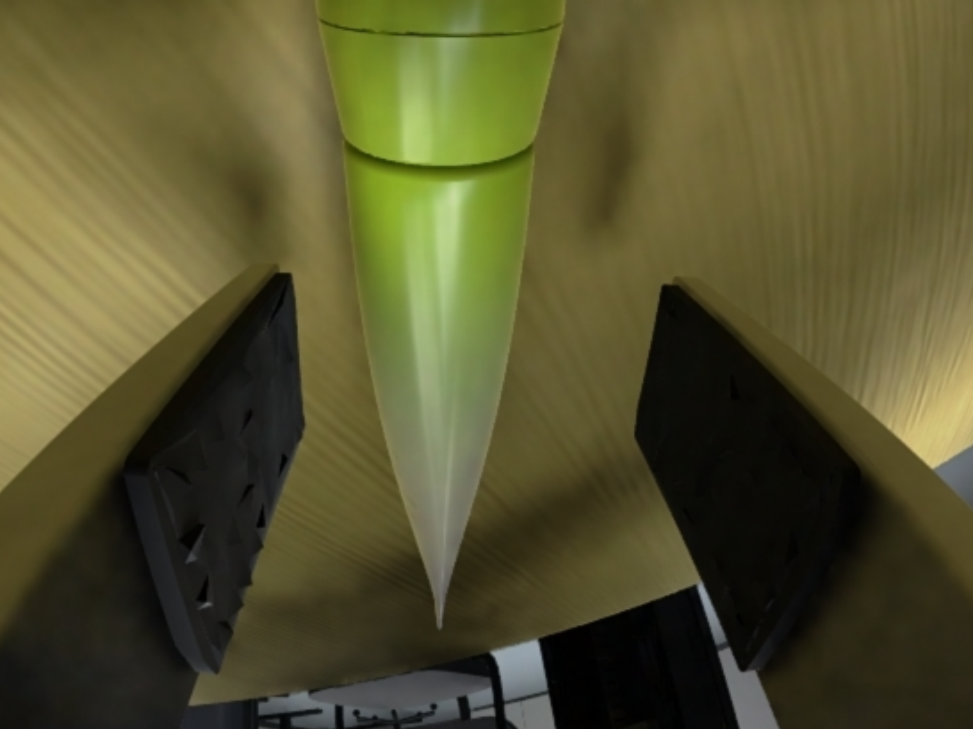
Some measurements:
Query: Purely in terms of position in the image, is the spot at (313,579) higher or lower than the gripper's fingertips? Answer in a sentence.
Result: The spot at (313,579) is lower in the image.
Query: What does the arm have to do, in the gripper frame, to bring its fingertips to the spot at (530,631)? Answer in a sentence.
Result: Go 4.1 cm to the right, 19.7 cm down and 11.1 cm forward.
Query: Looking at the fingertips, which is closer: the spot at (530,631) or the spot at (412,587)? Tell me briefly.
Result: The nearer one: the spot at (412,587).
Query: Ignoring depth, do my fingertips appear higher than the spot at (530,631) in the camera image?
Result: Yes.
